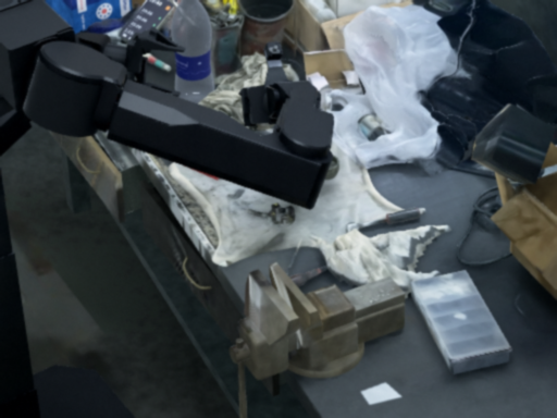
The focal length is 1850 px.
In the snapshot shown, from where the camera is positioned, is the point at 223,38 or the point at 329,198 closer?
the point at 329,198

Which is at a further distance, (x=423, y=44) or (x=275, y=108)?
(x=423, y=44)

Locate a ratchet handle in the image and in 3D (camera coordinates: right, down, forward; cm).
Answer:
(399, 216), at (22.3, 1.3, 339.7)

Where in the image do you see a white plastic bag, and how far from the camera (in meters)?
[395,48], 3.611 meters

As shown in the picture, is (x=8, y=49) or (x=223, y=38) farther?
(x=223, y=38)

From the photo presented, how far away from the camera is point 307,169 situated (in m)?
2.797

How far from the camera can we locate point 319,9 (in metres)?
3.736

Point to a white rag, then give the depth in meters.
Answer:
(361, 262), 3.286 meters

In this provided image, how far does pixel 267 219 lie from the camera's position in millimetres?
3414

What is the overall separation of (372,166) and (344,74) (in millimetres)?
242

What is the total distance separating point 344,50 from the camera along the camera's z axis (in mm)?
3666

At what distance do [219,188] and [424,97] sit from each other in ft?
1.452

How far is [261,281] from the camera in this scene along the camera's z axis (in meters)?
3.049

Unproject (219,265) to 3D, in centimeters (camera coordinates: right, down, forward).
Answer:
(-10.7, 10.1, 332.7)

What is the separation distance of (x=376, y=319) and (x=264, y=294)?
0.729 feet

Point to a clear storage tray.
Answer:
(458, 305)

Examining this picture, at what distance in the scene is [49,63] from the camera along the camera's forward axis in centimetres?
275.9

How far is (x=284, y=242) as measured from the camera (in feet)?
11.053

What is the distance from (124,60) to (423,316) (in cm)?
73.2

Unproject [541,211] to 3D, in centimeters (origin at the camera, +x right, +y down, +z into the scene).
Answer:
(44.6, 0.5, 313.4)

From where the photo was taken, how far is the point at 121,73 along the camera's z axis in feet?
9.212

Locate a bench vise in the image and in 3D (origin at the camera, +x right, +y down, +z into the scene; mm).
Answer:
[331,349], at (88, 236, 3094)
